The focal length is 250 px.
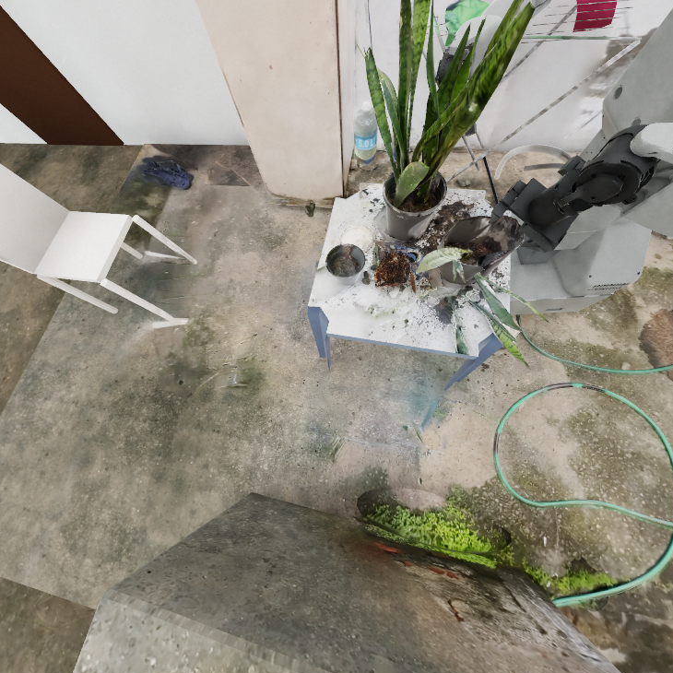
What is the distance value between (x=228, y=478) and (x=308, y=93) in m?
1.839

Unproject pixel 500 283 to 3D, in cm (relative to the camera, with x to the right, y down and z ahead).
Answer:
(54.6, -17.7, 83.1)

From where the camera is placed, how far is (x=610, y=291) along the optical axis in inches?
43.03

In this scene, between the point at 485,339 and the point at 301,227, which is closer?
the point at 485,339

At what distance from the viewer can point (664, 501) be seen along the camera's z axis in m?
1.082

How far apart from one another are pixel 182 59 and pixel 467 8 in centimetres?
164.8

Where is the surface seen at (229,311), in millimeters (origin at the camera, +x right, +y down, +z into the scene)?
(-673, -159, 1589)

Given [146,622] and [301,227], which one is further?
[301,227]

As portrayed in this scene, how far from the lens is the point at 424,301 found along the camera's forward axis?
2.766 feet

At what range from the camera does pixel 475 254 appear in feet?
2.695

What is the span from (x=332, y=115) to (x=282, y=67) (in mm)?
253

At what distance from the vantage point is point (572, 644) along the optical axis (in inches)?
27.32

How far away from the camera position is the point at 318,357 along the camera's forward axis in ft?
4.711

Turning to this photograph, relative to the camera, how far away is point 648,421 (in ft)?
3.826

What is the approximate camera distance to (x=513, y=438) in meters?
1.205

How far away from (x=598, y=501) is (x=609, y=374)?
0.593m

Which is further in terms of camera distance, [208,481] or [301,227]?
[301,227]
